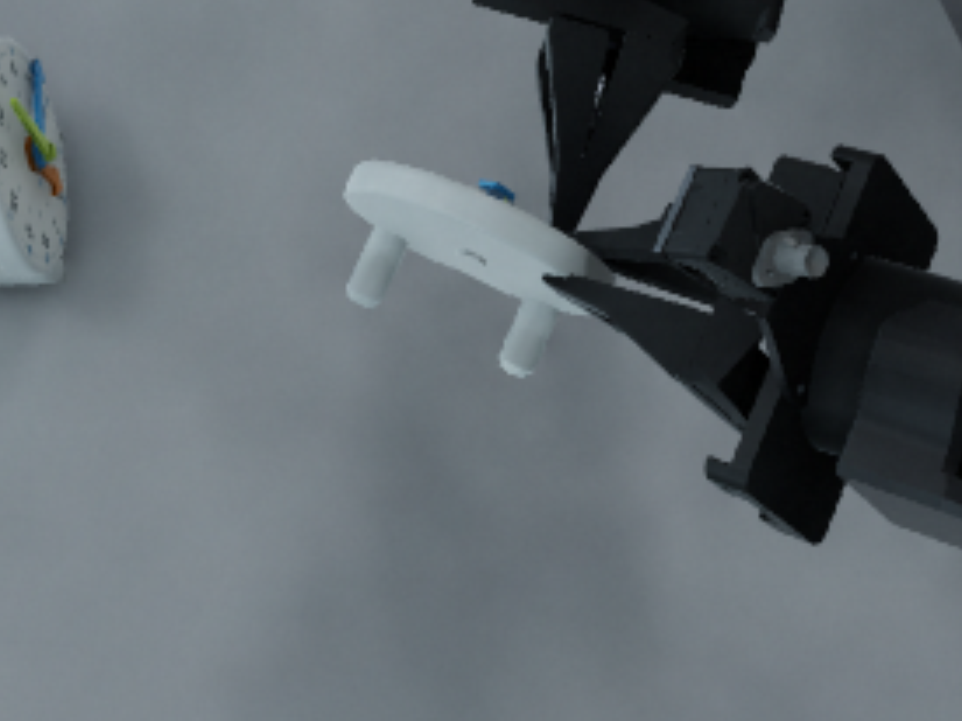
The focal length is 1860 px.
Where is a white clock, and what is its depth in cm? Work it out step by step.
Position in the image: (29, 162)
Edge pixels: (4, 39), (19, 282)
Size in pixels = √((19 − 4)² + (282 − 39)²) = 243 px
Physical size ≈ 9.3 cm
Depth = focal length × physical size / size in pixels = 1860 × 9.3 / 243 = 71.2 cm
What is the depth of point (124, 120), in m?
0.782
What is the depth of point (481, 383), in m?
0.751
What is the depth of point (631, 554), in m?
0.725
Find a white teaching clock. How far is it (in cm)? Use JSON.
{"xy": [414, 197], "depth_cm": 56.6}
